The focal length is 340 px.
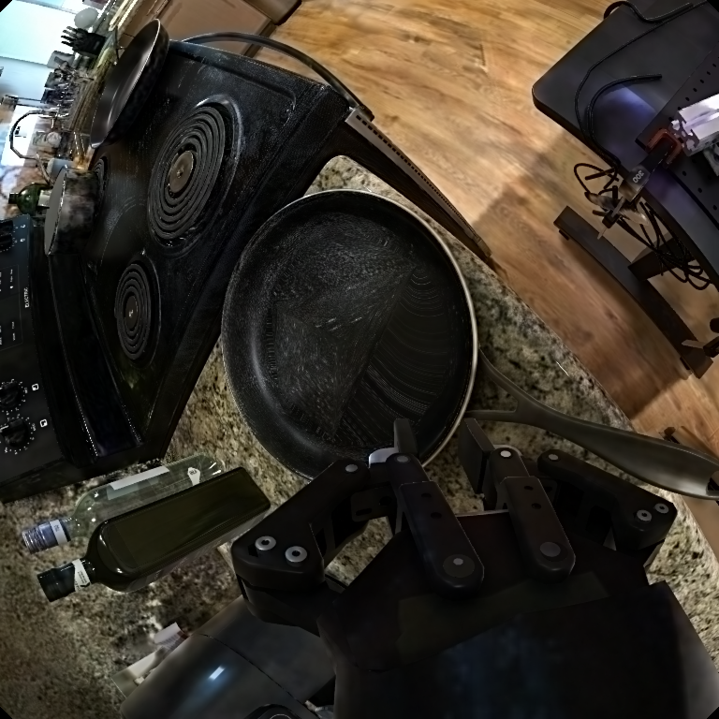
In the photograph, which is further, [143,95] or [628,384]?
[628,384]

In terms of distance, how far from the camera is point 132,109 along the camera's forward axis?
1.363 feet

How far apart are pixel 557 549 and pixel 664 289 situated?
122.7cm

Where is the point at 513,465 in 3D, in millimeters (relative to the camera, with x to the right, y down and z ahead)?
(54, 37, 109)

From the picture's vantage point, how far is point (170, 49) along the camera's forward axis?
1.322ft

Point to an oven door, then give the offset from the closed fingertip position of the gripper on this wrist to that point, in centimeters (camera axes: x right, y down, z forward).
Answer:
[355,119], offset (-4.1, -28.8, 13.5)

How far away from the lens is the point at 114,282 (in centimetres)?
51.2

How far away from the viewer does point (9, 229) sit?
499 mm

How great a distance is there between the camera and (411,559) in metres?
0.074

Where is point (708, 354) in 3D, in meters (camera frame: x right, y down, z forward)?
(0.475, -0.007, 0.296)

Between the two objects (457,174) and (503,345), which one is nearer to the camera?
(503,345)

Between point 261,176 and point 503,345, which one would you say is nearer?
point 503,345

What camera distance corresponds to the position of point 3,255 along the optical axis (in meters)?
0.463

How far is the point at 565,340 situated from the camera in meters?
0.996

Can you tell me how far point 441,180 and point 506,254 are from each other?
1.224ft

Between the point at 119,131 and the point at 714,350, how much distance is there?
104.3 cm

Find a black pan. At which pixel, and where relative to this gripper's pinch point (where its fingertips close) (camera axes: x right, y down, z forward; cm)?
(381, 337), offset (-1.7, -5.7, 14.5)

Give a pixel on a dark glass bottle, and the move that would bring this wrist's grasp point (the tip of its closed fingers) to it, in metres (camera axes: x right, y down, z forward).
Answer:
(169, 524), offset (-0.243, 0.143, 0.141)

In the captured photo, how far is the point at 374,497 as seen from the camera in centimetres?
11.3

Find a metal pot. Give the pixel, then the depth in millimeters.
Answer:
(81,222), 528 millimeters

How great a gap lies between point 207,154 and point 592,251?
100.7 centimetres
